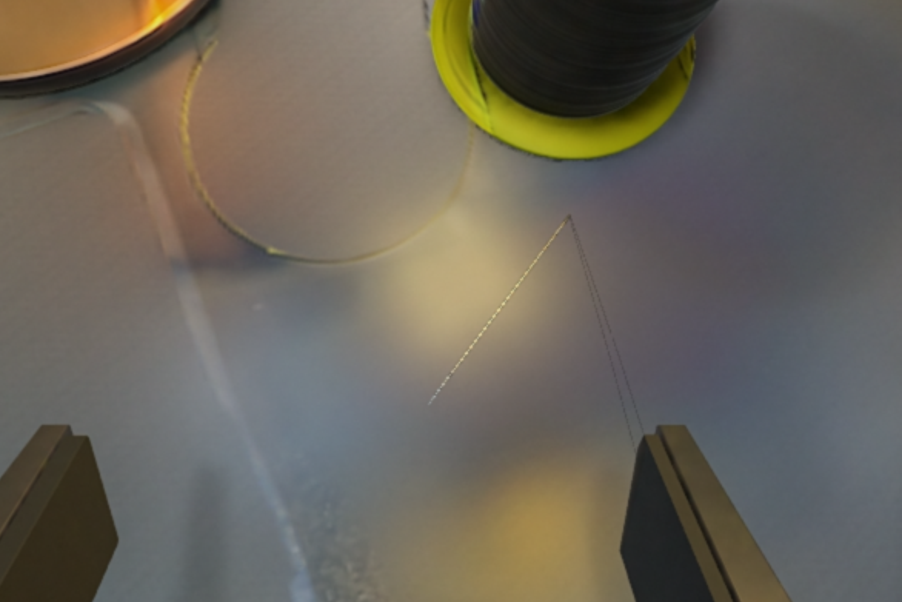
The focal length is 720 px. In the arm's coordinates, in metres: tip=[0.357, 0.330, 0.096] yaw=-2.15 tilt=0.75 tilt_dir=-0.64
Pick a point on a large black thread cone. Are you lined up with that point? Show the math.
Large black thread cone: at (579, 79)
Where the gripper would land if lowered vertically: (366, 476)
Offset right in the image ≈ 0.049 m
Offset up in the image ≈ 0.091 m
Image right, in the arm's axes = (cos(yaw), sin(yaw)) = (cos(-2.15), sin(-2.15)) = (-0.547, -0.837)
Image up, in the arm's axes = (-sin(yaw), cos(yaw)) = (0.837, -0.547)
Move = offset right · image right + offset up · image up = 0.049 · (-0.547, -0.837) + 0.091 · (0.837, -0.547) = (0.049, -0.091) m
New position = tip + move = (0.357, 0.330) + (0.049, -0.091) = (0.406, 0.239) m
Distance to move = √(0.049² + (-0.091)²) = 0.103 m
Lined up (within 0.02 m)? 0.103 ≥ 0.02, so no
